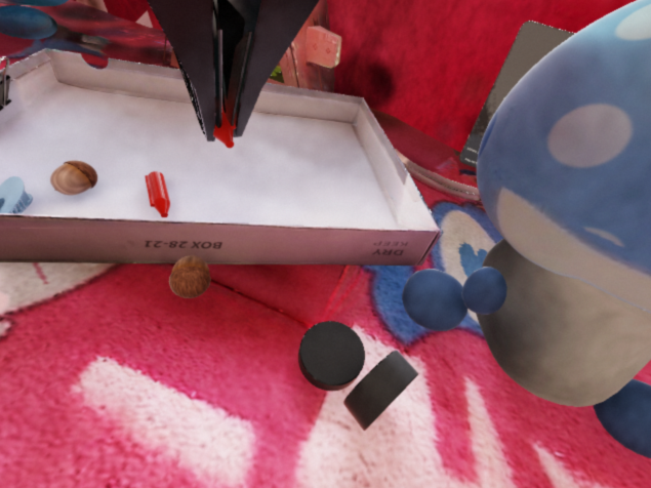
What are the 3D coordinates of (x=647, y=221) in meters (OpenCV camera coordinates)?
(0.092, -0.006, 0.081)

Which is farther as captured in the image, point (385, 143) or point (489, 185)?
point (385, 143)

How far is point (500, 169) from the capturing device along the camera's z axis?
0.11 m

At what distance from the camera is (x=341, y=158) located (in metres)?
0.28

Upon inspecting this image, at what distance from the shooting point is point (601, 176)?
8.4 cm

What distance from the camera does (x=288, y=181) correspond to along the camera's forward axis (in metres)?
0.24

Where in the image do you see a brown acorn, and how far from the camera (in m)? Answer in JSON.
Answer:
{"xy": [188, 277], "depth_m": 0.148}

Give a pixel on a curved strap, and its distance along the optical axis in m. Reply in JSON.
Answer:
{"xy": [474, 195], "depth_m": 0.263}

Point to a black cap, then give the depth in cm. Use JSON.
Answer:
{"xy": [368, 406], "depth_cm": 11.4}

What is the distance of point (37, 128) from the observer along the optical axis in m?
0.23

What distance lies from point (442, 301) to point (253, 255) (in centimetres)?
10.5

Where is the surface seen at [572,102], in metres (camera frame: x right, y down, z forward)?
(0.077, -0.044, 0.089)

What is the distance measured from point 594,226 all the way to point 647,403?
0.356 feet

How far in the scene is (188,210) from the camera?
0.655ft

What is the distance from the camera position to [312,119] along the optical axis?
0.33 m

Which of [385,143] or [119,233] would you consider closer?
[119,233]

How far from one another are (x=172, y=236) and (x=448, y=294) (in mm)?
143

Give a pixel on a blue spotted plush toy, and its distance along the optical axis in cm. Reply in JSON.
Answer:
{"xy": [586, 143], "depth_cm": 8.5}

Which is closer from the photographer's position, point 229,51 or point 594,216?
point 594,216

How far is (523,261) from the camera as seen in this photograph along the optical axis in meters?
0.13

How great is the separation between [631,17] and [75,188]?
10.24 inches
